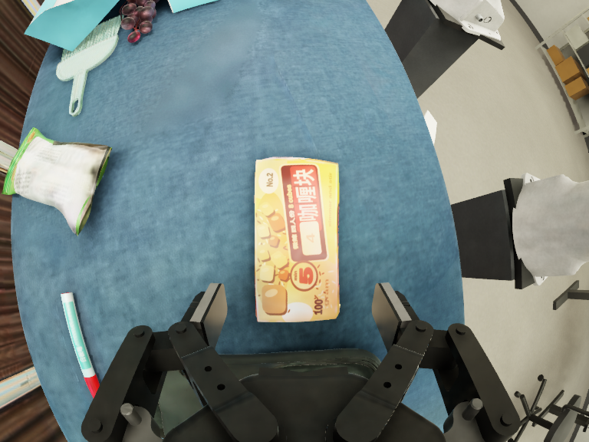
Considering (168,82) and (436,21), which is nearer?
(168,82)

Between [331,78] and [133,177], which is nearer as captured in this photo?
[133,177]

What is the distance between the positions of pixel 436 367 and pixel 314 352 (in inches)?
6.15

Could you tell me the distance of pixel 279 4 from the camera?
0.288m

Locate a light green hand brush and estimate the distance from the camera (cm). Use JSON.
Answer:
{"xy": [75, 66], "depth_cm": 22.7}

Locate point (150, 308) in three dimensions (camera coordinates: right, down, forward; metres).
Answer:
(-0.144, 0.088, 0.219)

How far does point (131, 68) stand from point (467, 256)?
0.606 m

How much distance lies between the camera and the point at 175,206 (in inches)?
9.27

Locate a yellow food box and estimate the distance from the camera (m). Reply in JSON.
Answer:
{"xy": [293, 224], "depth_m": 0.233}

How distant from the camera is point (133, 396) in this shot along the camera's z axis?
0.061 metres

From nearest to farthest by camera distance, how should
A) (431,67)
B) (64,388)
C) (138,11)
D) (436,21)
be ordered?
1. (64,388)
2. (138,11)
3. (436,21)
4. (431,67)

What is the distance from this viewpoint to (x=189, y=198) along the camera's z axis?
0.782ft

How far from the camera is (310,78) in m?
0.273

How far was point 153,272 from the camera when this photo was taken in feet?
0.736

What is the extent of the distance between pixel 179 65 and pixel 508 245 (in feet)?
1.715

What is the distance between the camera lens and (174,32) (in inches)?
10.25

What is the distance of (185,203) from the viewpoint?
9.34 inches

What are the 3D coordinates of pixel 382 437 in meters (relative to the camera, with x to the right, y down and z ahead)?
(0.024, 0.060, 0.050)

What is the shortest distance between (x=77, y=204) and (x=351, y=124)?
0.302 m
